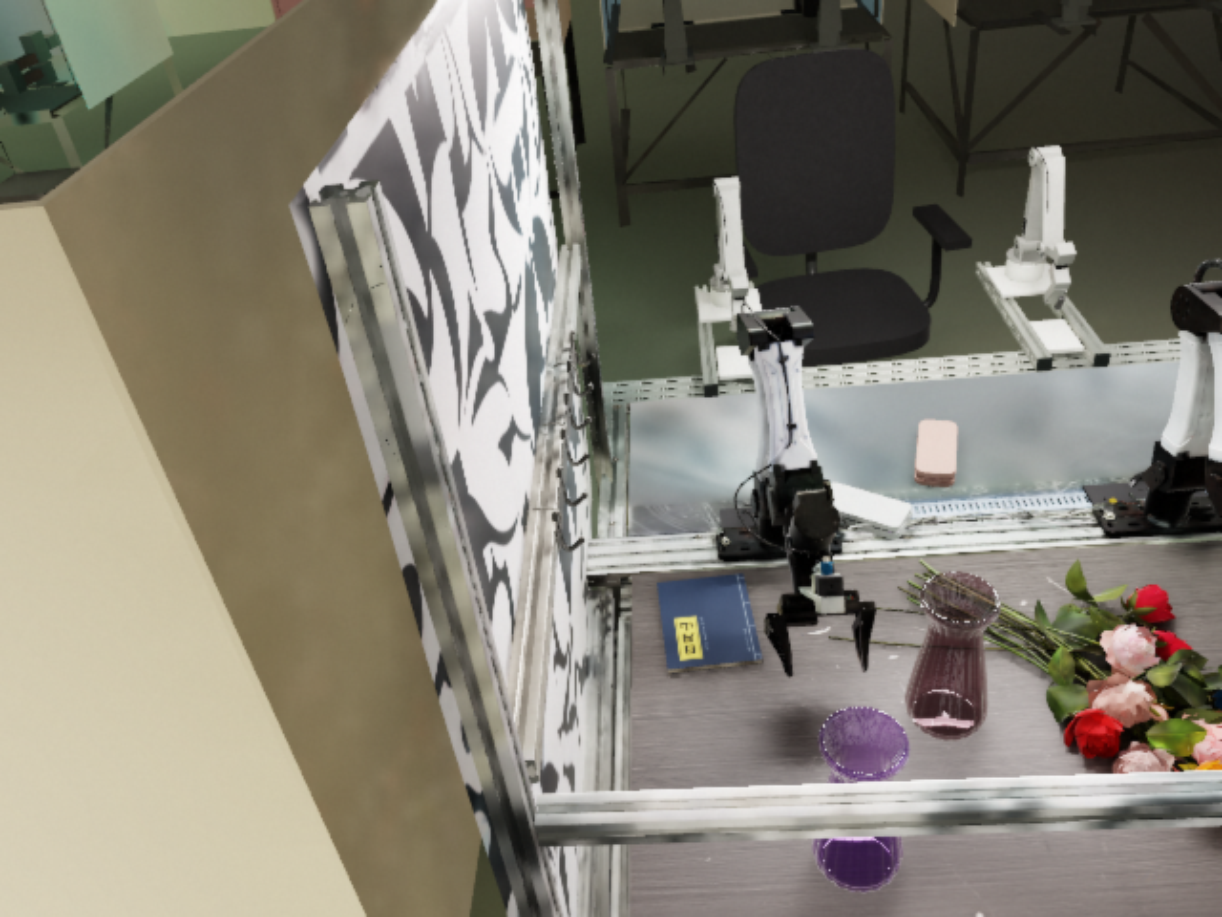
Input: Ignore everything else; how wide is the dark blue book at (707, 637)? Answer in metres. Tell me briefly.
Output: I'd say 0.14 metres.
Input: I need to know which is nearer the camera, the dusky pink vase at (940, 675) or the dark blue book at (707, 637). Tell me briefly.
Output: Closer: the dusky pink vase
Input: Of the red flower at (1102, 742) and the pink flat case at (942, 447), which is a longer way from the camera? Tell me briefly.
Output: The pink flat case, I'd say.
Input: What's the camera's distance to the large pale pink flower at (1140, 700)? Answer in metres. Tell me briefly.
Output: Roughly 1.24 metres.
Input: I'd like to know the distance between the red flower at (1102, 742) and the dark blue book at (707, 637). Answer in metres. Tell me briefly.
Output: 0.54 metres
